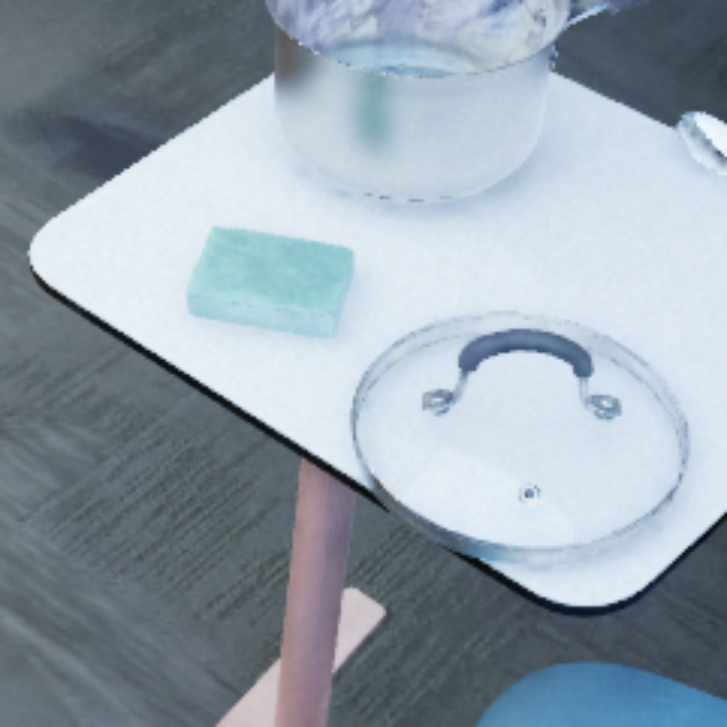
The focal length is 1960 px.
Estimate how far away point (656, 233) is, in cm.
111.8
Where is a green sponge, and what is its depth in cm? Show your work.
Location: (273, 285)
Edge pixels: (196, 267), (346, 294)
Size in the image = √((346 - 196)² + (294 - 267)²) = 152 px
Physical size ≈ 8.2 cm
Distance = focal length · physical size / size in the image = 1960 · 8.2 / 152 = 105.7 cm
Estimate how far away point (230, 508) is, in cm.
177.7
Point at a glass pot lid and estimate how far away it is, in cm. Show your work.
Location: (460, 466)
Edge pixels: (352, 437), (690, 437)
Size in the image = 690 - 352 = 338 px
Physical size ≈ 16.6 cm
Distance = focal length · physical size / size in the image = 1960 · 16.6 / 338 = 96.3 cm
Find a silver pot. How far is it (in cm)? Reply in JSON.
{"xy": [426, 98], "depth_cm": 107.2}
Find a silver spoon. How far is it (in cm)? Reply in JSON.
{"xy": [713, 146], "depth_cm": 117.8}
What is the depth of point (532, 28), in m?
1.177
